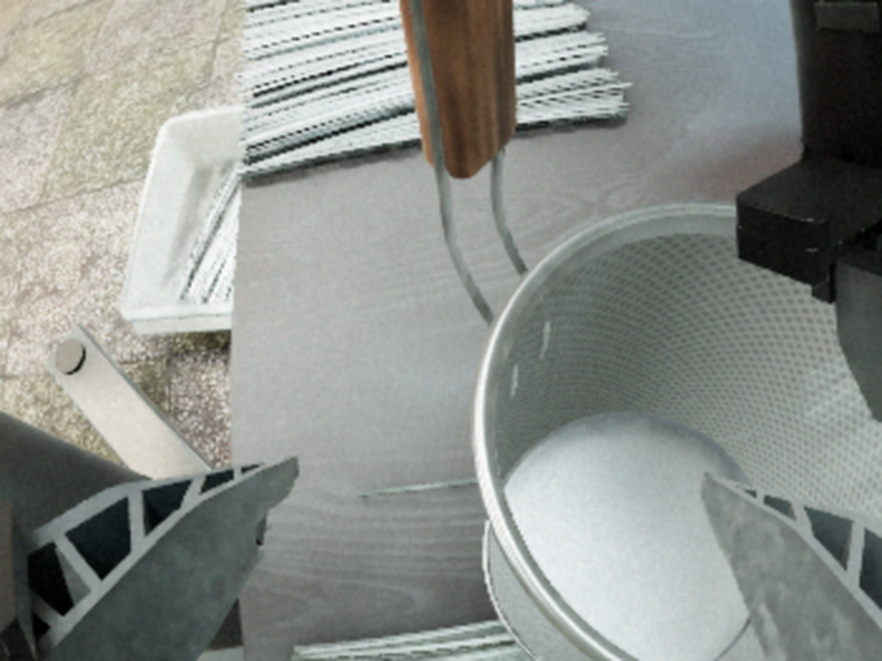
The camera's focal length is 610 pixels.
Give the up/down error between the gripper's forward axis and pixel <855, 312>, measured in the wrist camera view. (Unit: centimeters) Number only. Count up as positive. 2.2
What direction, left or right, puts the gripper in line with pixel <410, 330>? left
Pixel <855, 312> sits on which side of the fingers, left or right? right
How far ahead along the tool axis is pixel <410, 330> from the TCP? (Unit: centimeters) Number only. 28.8
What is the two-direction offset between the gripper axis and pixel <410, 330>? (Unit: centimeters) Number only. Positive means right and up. [-6.8, -4.1]
